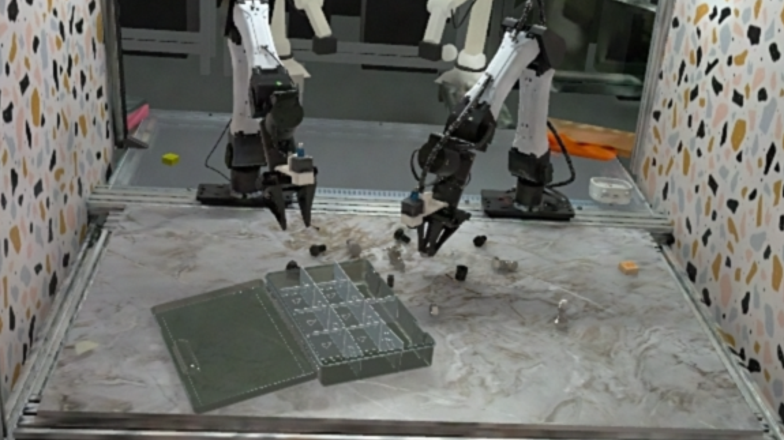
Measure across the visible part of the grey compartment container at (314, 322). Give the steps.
Actual span ≈ 40.2 cm
Opposite edges: (169, 356), (406, 307)
Apparent span = sqrt((406 - 169)^2 + (356 - 307)^2) = 242 px
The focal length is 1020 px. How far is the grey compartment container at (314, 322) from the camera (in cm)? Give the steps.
Distance = focal length * actual span / apparent span = 1020 * 40.2 / 242 = 169.4 cm
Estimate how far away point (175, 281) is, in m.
1.84
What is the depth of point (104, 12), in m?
2.23
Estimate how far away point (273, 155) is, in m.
1.81
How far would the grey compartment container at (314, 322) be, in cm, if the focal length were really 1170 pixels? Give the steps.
Distance = focal length * actual span / apparent span = 1170 * 40.2 / 242 = 194.4 cm
